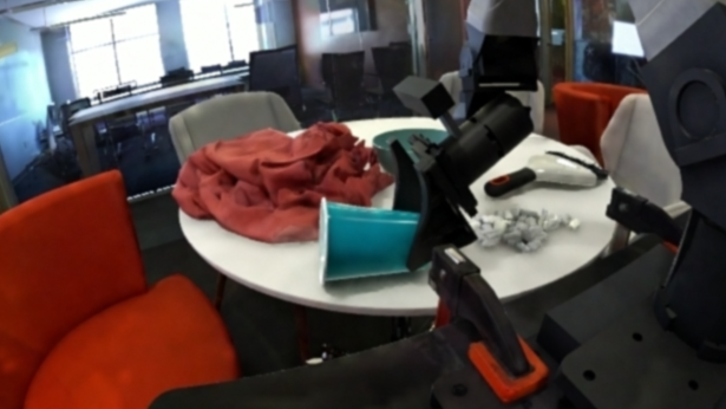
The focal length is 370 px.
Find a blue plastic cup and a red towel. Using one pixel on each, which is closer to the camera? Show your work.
Blue plastic cup: at (357, 253), depth ~ 36.5 cm
Red towel: at (246, 182), depth ~ 58.9 cm
Comparison: 36.5 < 58.9
Closer: blue plastic cup
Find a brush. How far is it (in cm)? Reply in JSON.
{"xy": [538, 163], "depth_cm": 58.5}
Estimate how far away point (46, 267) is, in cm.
74.6
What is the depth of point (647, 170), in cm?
102.0
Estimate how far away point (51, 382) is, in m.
0.60
